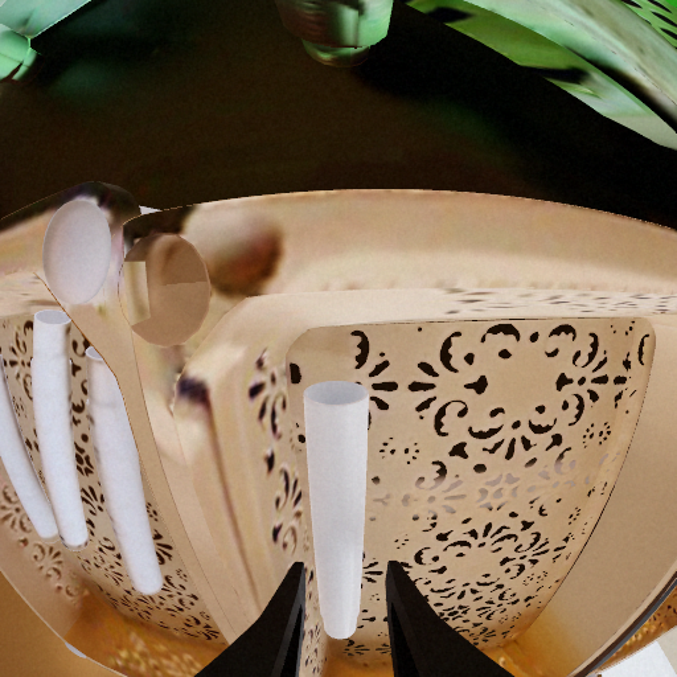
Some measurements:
1. Can you confirm the white tube at (52, 397) lies to the right of the end effector?
nope
2. Can you confirm the spot at (570, 410) lies to the right of the end effector?
yep
3. Can you confirm the spot at (69, 517) lies to the right of the end effector?
nope
4. Can you confirm the spot at (562, 341) lies to the right of the end effector?
yep
5. In its own camera frame, must the tool tip rise or drop to point straight at the white tube at (52, 397)?
up
6. how far ahead along the gripper direction is the spot at (562, 341)
Answer in m. Number only.
0.021
